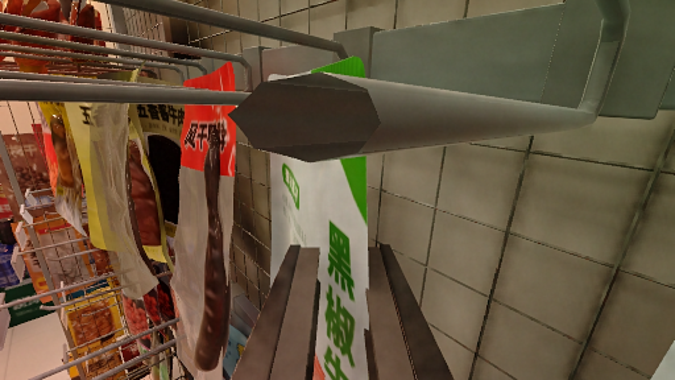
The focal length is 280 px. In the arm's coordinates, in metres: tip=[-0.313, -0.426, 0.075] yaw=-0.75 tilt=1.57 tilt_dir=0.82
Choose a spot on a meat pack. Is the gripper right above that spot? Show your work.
Meat pack: pixel (106, 158)
Spot straight below the gripper: below the image
Gap right in the image ≈ -0.185 m
Gap up in the image ≈ 0.125 m
Image right, in the arm's axes = (cos(yaw), sin(yaw)) = (cos(-0.75), sin(-0.75)) = (0.732, -0.682)
Image up, in the arm's axes = (-sin(yaw), cos(yaw)) = (0.682, 0.732)
Move = gap right × image right + gap up × image up = -0.185 × (0.732, -0.682) + 0.125 × (0.682, 0.732) = (-0.050, 0.218) m
Target = tip + move = (-0.313, -0.426) + (-0.050, 0.218) = (-0.363, -0.208) m
Distance to move = √((-0.050)² + 0.218²) = 0.224 m
Lined up (within 0.02 m)? 0.224 ≥ 0.02, so no
